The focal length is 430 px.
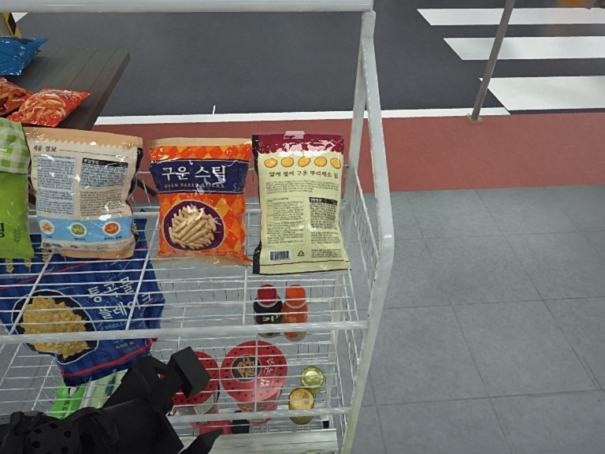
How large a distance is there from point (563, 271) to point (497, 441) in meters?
0.903

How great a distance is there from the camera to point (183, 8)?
54.8 centimetres

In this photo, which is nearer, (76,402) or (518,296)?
(76,402)

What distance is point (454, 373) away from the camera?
153.0 centimetres

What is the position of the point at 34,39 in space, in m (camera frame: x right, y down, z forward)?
(-1.044, -0.728, 1.670)

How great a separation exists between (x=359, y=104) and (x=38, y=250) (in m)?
0.594

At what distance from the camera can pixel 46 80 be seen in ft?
5.295

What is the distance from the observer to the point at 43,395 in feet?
4.760

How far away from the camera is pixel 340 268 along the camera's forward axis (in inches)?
26.87

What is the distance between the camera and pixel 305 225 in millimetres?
659

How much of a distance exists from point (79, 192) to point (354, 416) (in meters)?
0.609

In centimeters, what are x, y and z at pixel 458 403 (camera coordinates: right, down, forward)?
(52.6, 59.6, 145.2)

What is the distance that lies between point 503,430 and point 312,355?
26.33 inches

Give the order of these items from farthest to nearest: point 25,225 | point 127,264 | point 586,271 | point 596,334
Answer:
1. point 586,271
2. point 596,334
3. point 127,264
4. point 25,225

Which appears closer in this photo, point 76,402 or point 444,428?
point 76,402

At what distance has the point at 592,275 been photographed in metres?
1.886

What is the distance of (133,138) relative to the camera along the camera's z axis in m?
0.666
